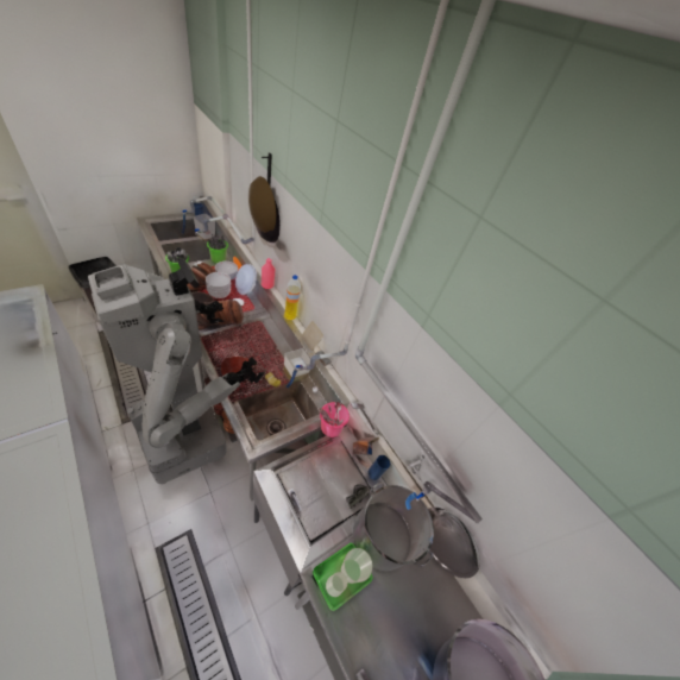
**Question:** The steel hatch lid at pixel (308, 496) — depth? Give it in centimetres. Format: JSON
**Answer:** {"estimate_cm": 167}

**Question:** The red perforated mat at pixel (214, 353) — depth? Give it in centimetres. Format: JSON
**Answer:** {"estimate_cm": 217}

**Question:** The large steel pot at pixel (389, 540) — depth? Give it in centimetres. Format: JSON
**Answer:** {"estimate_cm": 161}

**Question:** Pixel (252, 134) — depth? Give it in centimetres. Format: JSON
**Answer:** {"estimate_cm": 210}

